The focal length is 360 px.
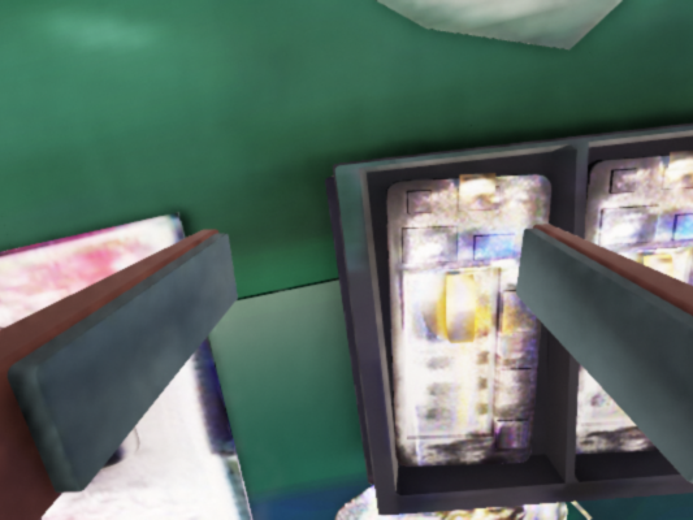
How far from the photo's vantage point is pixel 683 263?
161mm

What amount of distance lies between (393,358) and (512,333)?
0.202ft

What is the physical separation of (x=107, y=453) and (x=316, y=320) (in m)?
0.174

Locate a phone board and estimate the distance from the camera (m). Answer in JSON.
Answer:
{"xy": [489, 338], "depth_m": 0.179}

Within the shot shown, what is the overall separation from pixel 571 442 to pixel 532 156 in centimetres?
14.5

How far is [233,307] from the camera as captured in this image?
229 mm

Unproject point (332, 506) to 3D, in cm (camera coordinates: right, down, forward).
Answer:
(-0.9, 18.1, 26.4)

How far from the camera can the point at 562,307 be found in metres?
0.074

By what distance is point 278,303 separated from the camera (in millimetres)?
226

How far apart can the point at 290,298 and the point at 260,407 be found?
0.082 meters

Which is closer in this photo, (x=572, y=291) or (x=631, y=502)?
(x=572, y=291)

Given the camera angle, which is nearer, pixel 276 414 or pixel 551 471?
pixel 551 471

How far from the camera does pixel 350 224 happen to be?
0.156 m

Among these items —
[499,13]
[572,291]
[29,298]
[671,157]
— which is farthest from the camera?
[29,298]

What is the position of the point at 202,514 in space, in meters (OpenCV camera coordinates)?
(-0.105, 0.187, 0.271)

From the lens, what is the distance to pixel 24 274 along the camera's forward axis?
9.11 inches

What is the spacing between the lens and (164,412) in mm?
250

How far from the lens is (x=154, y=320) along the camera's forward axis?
6.5cm
